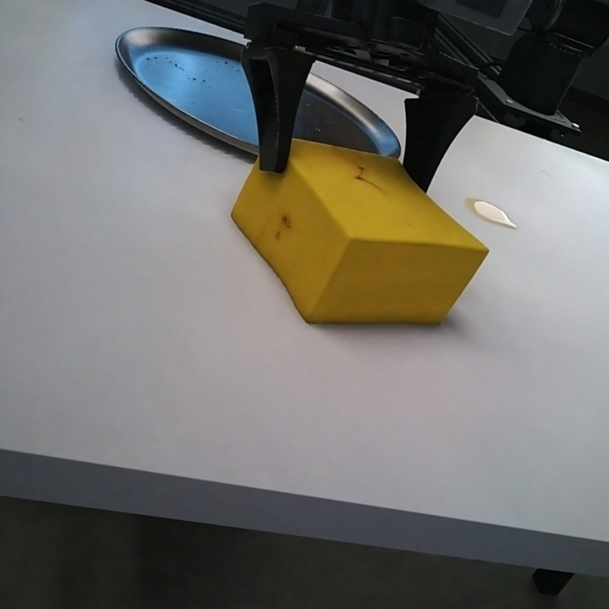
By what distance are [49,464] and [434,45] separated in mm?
1152

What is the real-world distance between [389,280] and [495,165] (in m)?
0.459

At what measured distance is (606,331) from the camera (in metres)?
0.636

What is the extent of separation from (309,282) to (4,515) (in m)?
0.919

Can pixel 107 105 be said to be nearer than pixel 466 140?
Yes

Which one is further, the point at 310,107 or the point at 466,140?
the point at 466,140

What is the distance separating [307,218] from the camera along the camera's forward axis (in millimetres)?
485

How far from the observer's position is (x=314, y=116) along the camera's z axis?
792 mm

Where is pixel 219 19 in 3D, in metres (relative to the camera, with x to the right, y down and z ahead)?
(-0.103, -0.346, 1.027)

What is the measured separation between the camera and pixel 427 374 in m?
0.482

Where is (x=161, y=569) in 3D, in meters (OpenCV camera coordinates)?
(-0.211, 0.391, 1.249)

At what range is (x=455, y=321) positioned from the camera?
0.553 meters

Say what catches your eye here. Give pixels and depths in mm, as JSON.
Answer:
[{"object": "yellow sponge", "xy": [375, 242], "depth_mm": 459}]

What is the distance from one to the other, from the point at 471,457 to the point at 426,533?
0.191 ft

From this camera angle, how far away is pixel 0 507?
4.039 feet

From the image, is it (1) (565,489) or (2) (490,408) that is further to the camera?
(2) (490,408)

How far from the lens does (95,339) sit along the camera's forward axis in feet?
1.289

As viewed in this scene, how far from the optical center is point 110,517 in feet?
4.242
